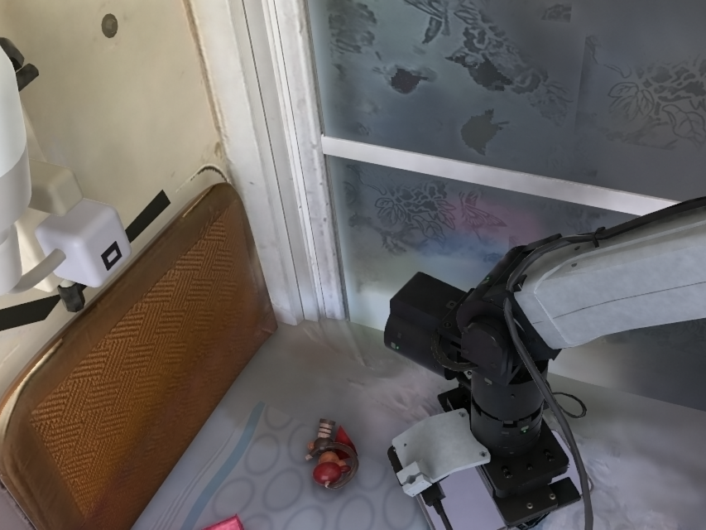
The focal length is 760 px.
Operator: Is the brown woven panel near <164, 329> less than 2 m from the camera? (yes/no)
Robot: yes
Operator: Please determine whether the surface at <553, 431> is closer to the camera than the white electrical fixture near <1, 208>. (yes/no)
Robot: no
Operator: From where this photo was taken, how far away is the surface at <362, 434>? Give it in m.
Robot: 0.789 m
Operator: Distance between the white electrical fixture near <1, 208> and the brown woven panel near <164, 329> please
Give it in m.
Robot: 0.354 m
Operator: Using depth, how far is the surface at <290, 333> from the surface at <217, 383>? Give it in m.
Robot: 0.129 m
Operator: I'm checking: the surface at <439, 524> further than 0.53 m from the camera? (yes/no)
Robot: yes
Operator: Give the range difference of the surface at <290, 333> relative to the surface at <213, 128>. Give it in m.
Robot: 0.160 m
